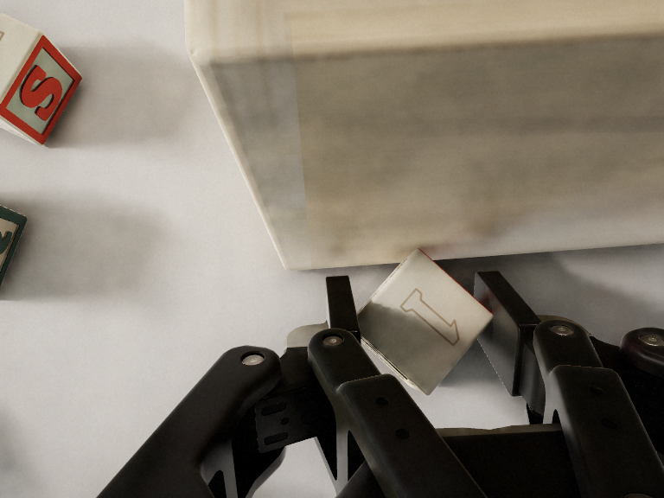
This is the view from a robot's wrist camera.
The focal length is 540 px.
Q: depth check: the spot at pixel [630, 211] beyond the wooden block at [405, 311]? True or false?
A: False.
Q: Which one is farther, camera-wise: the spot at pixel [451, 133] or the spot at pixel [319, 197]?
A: The spot at pixel [319, 197].
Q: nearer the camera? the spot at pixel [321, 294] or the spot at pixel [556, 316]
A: The spot at pixel [556, 316].
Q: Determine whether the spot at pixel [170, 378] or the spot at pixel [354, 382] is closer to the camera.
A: The spot at pixel [354, 382].
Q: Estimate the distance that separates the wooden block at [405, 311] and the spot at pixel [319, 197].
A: About 6.8 cm.
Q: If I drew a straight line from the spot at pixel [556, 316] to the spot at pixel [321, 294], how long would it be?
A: About 7.6 cm.
